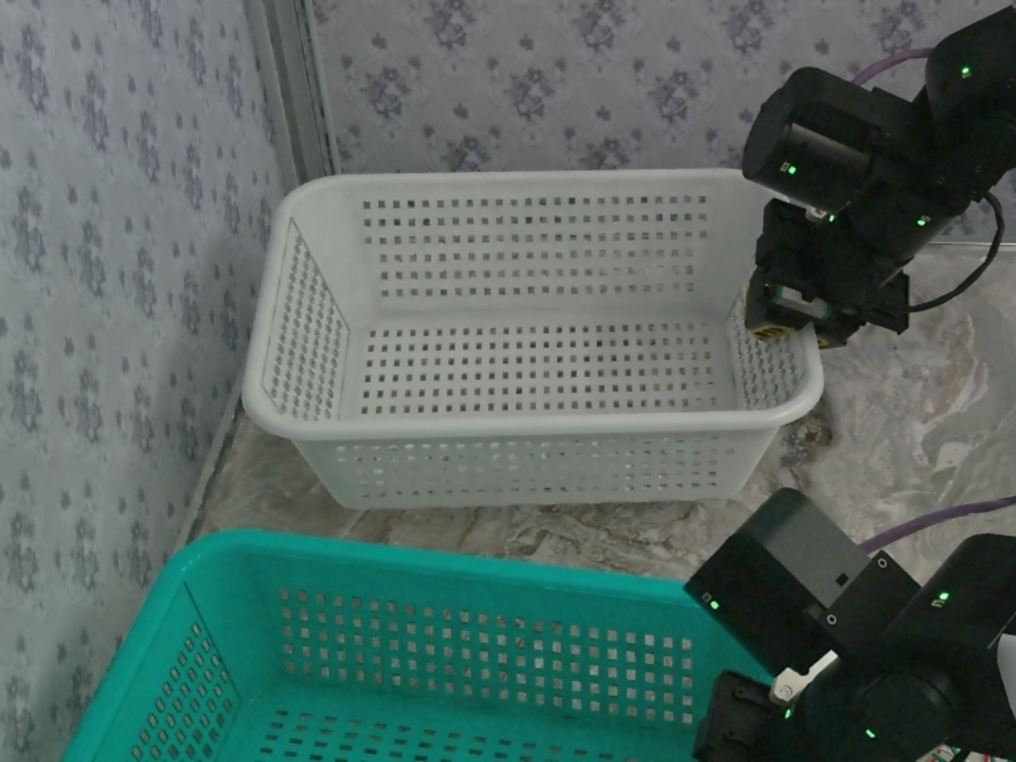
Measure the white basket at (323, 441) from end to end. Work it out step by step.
True size ~ 35.3 cm
Edge pixels: (250, 343), (814, 334)
Apparent size = sqrt((814 - 250)**2 + (343 - 334)**2) = 564 px
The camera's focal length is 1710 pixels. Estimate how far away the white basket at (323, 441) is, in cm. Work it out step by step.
Depth = focal length * true size / apparent size = 1710 * 35.3 / 564 = 107.0 cm
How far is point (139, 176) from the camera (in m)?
1.078
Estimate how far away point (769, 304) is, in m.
1.054
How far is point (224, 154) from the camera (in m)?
1.243
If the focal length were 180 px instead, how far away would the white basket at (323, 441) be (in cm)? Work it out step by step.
Depth = focal length * true size / apparent size = 180 * 35.3 / 564 = 11.3 cm
